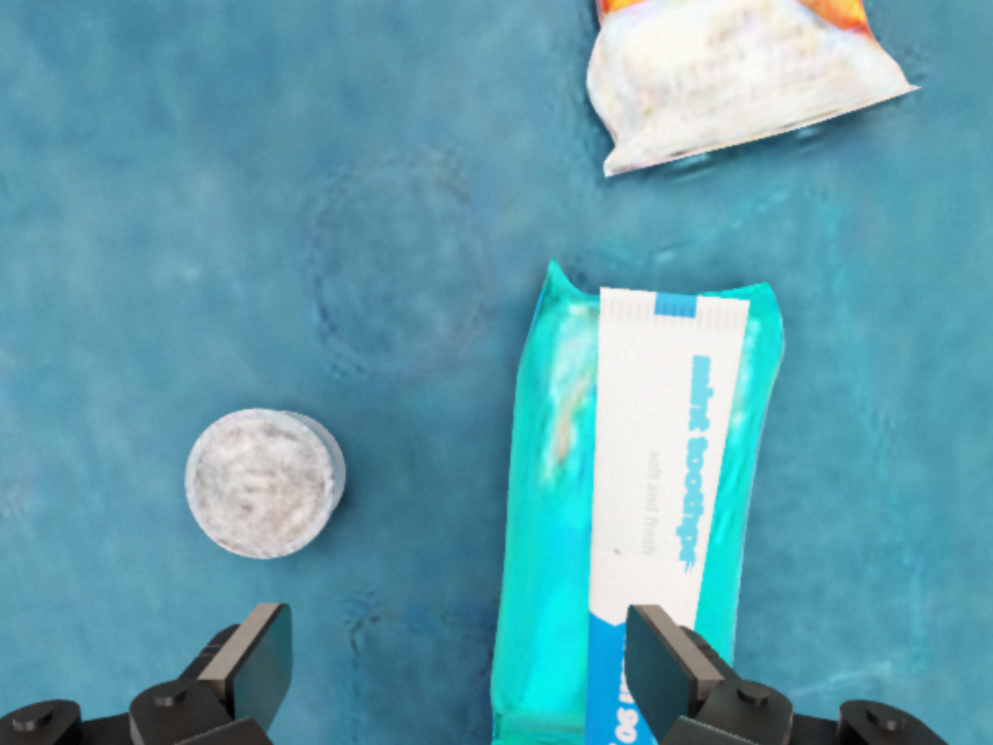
[request] Point (987, 416): how far in front of the fingers, along the direction the hand points?
[reply] 10.6 cm.
[request] After going 15 cm forward, am I still short of point (506, 339)?
[reply] No.
[request] For alignment with point (987, 416), what lateral step should the arm take?
[reply] 23.3 cm to the right.
[request] Compute the x-y correction (gripper frame, no approach) needed to point the gripper at point (506, 339).
[reply] 2.2 cm to the right; 7.9 cm up.
[request] What vertical correction in the tool frame aligns the tool tip with point (987, 416)?
[reply] 4.6 cm up.
